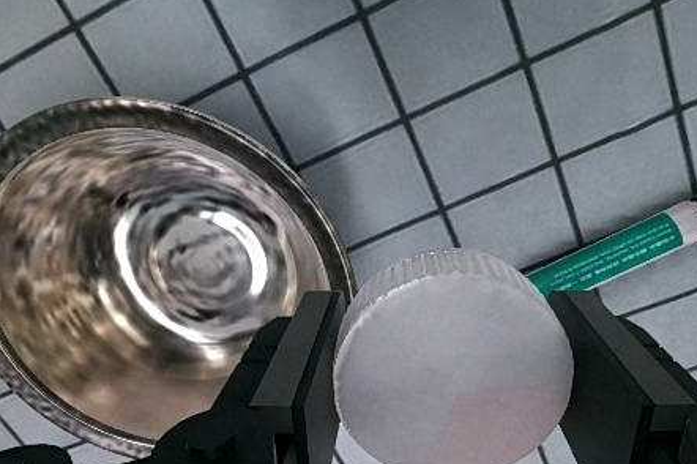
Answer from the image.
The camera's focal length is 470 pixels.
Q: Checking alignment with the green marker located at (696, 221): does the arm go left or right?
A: Right
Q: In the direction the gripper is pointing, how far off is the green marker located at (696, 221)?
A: 3.7 inches
